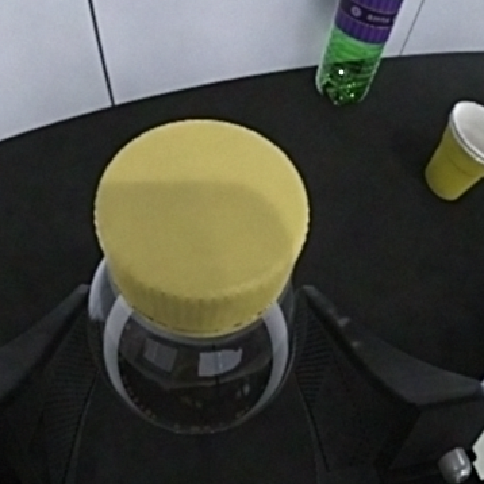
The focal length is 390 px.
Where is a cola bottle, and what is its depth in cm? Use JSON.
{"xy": [143, 372], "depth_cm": 7.5}
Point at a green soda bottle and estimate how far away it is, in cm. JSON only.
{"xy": [356, 47], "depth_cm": 33.5}
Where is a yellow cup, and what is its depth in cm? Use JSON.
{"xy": [452, 156], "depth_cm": 31.1}
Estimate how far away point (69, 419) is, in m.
0.089
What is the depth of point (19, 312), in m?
0.311
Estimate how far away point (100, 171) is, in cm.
37.5
